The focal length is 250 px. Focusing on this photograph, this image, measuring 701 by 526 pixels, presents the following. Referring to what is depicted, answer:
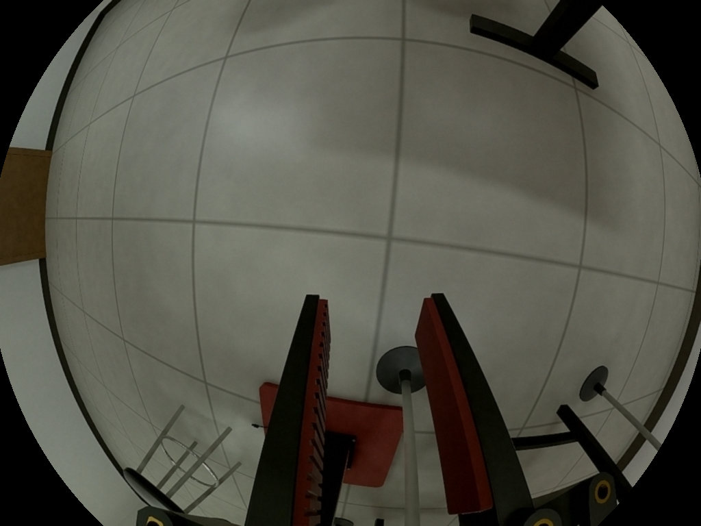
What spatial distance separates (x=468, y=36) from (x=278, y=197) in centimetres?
76.7

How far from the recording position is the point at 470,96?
0.51m

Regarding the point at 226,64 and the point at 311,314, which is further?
the point at 226,64

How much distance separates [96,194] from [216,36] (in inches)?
38.23

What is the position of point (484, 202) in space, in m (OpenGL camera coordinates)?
(0.334, 0.151, -0.547)

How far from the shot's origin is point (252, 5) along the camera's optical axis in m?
0.54

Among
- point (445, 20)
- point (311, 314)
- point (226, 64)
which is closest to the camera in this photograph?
point (311, 314)

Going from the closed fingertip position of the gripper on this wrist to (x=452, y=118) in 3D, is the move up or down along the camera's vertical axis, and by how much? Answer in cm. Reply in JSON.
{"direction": "up", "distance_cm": 39.4}

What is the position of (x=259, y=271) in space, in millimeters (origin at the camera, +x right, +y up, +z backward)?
(-252, -24, -659)

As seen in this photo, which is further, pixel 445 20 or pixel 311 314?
pixel 445 20

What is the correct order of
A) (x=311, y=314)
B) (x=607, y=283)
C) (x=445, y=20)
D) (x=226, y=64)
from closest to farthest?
(x=311, y=314)
(x=445, y=20)
(x=607, y=283)
(x=226, y=64)

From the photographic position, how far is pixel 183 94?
0.62m

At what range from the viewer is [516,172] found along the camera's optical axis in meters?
0.52

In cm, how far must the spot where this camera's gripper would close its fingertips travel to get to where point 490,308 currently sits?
61.7

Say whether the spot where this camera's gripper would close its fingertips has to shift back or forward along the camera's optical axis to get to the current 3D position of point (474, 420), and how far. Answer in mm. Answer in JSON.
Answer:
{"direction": "back", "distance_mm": 44}

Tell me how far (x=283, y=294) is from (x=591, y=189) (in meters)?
0.98

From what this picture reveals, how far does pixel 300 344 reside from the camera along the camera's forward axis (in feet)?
0.22

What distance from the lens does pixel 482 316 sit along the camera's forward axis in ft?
1.92

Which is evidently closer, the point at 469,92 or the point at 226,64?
the point at 469,92

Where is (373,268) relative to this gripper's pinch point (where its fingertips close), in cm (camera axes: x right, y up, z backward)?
(4.7, 0.9, -52.2)

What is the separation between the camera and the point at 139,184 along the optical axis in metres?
0.70

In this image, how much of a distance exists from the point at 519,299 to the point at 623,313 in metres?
0.55

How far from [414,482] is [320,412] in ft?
1.27

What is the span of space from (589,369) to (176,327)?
1.54 meters

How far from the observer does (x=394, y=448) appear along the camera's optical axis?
2.150ft

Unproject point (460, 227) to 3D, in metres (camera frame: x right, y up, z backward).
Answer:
(0.270, 0.087, -0.566)

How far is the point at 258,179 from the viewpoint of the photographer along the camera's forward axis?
0.62m
